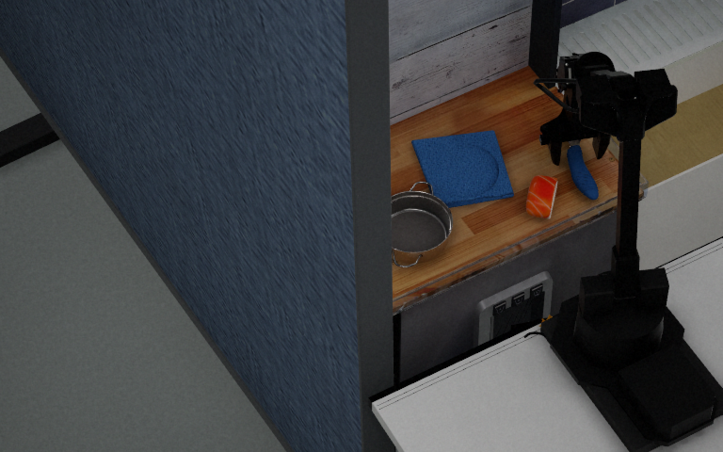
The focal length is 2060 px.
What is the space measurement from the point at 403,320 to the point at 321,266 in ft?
0.626

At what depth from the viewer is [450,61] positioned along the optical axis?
270.3 centimetres

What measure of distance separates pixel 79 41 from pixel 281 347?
57.5 cm

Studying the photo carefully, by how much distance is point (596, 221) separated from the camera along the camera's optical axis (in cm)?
270.0

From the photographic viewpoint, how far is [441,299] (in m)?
2.643

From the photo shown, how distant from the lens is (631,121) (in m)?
2.258

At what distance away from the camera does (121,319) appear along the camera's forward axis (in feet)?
10.586

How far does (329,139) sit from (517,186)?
1.564 ft

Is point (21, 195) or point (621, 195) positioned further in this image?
point (21, 195)

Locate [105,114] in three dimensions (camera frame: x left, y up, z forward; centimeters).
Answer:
(38.3, 16.7, 308.1)

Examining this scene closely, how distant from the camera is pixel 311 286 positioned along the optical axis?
2.563m

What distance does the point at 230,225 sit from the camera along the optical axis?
9.053 ft

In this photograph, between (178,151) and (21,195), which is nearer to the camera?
(178,151)

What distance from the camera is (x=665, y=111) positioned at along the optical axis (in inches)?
89.76

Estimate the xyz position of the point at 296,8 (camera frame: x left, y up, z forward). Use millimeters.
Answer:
(69, 228, 2165)

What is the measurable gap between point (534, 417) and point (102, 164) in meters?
1.053

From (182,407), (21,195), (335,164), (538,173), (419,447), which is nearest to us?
(335,164)
